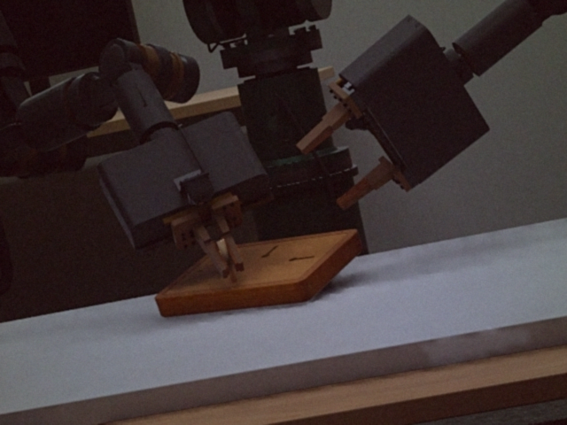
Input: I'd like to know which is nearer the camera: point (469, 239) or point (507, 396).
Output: point (507, 396)
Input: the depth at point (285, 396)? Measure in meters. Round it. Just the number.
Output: 1.3
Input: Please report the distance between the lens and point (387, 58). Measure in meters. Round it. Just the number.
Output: 1.6
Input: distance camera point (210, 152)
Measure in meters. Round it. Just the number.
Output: 1.6
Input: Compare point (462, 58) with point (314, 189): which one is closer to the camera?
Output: point (462, 58)
